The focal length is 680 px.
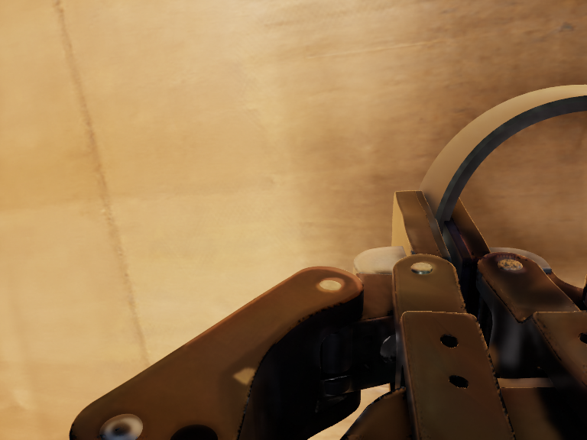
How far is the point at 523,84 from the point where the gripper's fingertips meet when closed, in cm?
7.1

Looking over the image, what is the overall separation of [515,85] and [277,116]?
0.080m

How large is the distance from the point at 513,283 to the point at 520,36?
114 mm

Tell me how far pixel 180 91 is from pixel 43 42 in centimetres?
6.0

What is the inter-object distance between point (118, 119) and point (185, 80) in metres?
0.033

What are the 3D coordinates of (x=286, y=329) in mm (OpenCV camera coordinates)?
(-1, 18, 109)

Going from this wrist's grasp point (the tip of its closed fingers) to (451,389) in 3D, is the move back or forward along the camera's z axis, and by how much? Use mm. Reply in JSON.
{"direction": "back", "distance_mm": 85}

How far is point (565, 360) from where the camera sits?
0.315ft

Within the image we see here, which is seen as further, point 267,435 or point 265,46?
point 265,46

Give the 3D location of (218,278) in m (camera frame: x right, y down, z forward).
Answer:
(-0.030, 0.023, 0.267)

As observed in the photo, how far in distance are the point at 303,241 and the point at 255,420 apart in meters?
0.152

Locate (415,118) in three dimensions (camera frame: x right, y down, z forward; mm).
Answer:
(41, -34, 226)

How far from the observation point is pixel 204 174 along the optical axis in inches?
10.07

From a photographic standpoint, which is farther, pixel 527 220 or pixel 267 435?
pixel 527 220

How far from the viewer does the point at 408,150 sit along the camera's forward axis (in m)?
0.229

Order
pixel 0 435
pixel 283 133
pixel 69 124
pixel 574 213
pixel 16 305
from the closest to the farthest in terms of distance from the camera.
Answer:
pixel 574 213
pixel 283 133
pixel 69 124
pixel 16 305
pixel 0 435

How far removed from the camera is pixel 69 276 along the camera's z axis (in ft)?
0.951

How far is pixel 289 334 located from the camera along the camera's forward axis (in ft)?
0.359

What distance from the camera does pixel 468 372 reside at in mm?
93

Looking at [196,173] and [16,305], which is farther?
[16,305]

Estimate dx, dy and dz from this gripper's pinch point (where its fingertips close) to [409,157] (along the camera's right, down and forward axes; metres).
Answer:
(0.007, -0.024, 0.056)

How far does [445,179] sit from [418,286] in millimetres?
42

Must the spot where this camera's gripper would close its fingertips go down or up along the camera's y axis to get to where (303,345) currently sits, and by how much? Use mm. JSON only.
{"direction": "down", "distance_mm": 18}

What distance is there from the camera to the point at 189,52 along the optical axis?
24.4cm

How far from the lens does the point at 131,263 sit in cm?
27.8

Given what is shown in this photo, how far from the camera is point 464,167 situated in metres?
0.149

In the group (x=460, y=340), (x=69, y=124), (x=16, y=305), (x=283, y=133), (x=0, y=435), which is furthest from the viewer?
(x=0, y=435)
